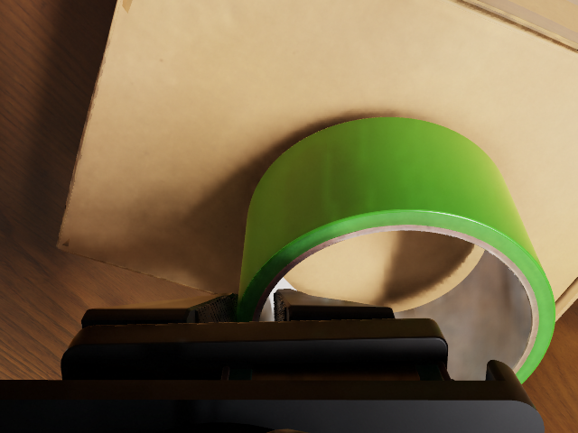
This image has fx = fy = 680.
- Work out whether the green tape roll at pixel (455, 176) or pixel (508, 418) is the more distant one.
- the green tape roll at pixel (455, 176)
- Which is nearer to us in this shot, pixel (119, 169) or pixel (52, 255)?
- pixel (119, 169)
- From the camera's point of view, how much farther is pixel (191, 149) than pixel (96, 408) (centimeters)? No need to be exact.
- 12 centimeters
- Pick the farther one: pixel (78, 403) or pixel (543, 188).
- pixel (543, 188)
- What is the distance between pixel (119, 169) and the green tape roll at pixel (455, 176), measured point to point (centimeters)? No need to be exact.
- 11 centimeters
